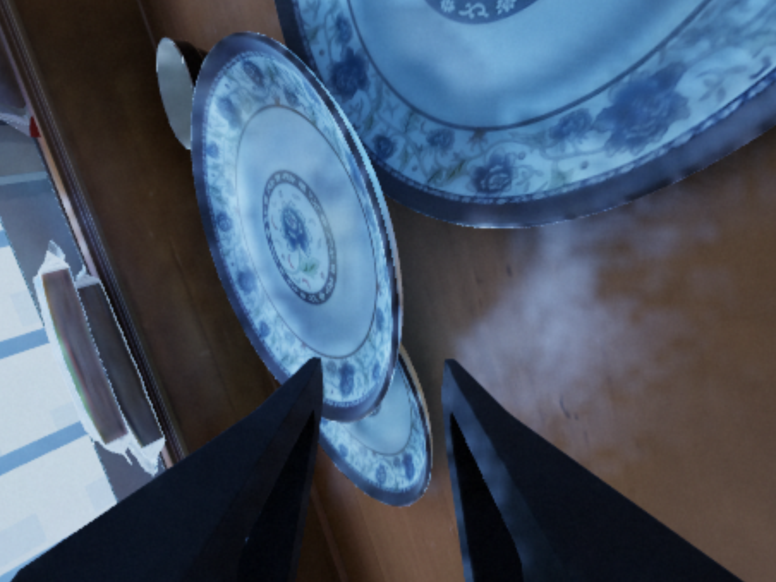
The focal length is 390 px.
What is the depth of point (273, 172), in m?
0.194
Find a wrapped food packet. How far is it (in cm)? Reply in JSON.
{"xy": [86, 388], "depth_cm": 26.7}
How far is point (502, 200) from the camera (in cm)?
11.1
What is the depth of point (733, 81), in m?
0.072
